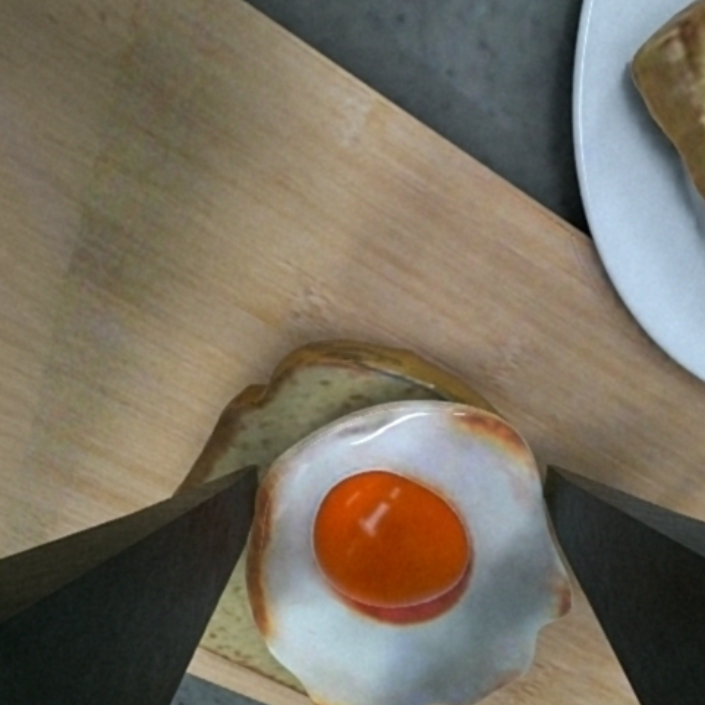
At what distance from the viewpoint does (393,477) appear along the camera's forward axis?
0.390 ft

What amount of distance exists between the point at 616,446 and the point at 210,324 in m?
0.138

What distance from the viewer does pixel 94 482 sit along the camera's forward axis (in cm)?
18.3

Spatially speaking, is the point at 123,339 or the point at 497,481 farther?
the point at 123,339

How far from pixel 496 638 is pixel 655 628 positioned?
66mm

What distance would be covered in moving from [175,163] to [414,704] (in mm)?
172

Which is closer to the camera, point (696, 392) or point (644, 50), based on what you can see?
point (644, 50)

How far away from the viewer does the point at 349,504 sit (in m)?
0.118

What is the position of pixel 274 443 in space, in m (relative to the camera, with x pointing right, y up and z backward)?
(-0.023, -0.028, -0.152)

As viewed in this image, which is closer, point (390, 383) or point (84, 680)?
point (84, 680)

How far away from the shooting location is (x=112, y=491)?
0.184 metres

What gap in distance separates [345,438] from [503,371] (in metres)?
0.062

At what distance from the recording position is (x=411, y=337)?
0.500 feet

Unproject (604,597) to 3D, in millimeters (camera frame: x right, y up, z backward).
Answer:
(52, -50, -97)

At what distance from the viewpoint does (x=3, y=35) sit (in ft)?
0.441

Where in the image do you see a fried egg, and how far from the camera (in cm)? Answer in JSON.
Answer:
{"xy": [434, 584], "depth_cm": 12.2}

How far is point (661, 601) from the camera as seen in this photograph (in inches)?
3.11

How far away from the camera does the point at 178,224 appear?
14.7 centimetres
